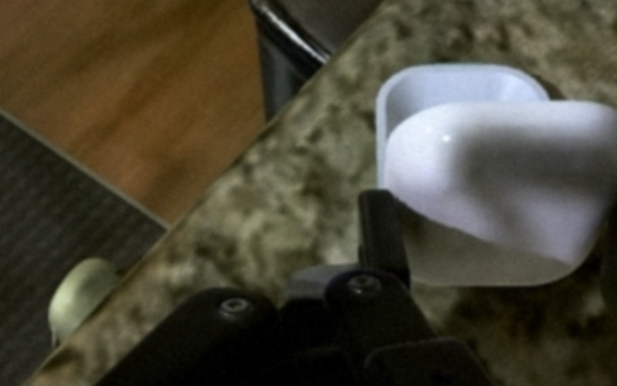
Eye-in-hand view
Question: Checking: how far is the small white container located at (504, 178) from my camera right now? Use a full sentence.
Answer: Seen from the camera, the small white container located at (504, 178) lies at a depth of 14.6 cm.

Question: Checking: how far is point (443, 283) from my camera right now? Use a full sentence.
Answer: Seen from the camera, point (443, 283) lies at a depth of 18.4 cm.

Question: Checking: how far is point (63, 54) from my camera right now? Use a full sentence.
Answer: Seen from the camera, point (63, 54) lies at a depth of 149.7 cm.

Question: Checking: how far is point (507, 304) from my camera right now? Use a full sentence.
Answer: Seen from the camera, point (507, 304) lies at a depth of 20.8 cm.

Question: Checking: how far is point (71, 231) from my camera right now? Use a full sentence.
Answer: Seen from the camera, point (71, 231) lies at a depth of 132.4 cm.

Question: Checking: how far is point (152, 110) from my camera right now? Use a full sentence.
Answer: Seen from the camera, point (152, 110) lies at a depth of 143.5 cm.

